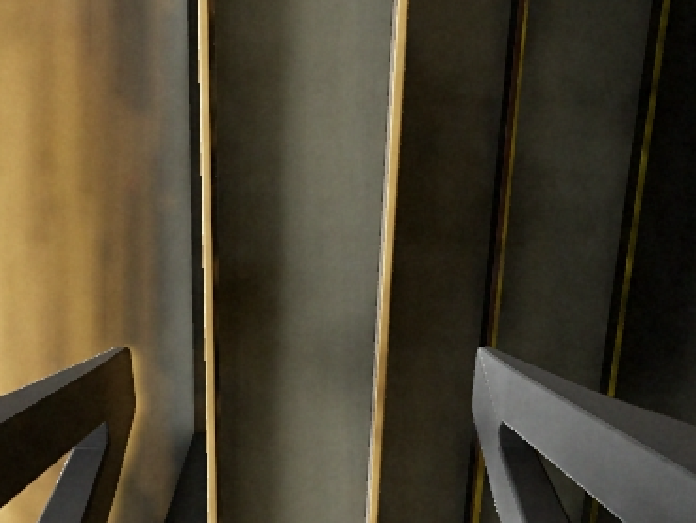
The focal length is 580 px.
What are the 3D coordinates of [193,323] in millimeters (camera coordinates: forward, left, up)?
(452, 122, -46)

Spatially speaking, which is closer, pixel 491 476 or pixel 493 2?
pixel 491 476

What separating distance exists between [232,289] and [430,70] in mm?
84

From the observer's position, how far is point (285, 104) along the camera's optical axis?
10.9 centimetres

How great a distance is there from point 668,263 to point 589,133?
40 mm

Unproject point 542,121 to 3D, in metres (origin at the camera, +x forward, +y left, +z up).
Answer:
(0.166, -0.055, 0.041)

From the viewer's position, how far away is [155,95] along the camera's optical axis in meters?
0.311

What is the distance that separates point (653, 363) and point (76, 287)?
195 millimetres

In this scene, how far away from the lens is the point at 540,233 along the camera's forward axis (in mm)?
177

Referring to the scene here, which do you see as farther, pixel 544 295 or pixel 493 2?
pixel 544 295

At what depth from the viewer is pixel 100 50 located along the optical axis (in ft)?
0.740

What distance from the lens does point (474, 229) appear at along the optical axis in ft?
0.573

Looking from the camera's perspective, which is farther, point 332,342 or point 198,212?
point 198,212

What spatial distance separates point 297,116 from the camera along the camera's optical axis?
0.360 ft

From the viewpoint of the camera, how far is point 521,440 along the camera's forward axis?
0.347 feet

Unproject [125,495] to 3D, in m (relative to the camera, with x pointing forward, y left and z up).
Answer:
(0.303, 0.114, -0.116)

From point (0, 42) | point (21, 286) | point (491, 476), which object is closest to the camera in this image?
point (491, 476)

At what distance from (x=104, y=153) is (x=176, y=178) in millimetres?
133

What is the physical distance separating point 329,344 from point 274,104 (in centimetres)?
5.2

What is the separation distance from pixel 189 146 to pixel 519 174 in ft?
0.963

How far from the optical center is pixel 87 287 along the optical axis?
0.232 metres

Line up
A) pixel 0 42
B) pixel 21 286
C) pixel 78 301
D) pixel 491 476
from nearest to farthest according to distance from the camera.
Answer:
1. pixel 491 476
2. pixel 0 42
3. pixel 21 286
4. pixel 78 301

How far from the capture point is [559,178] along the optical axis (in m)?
0.172
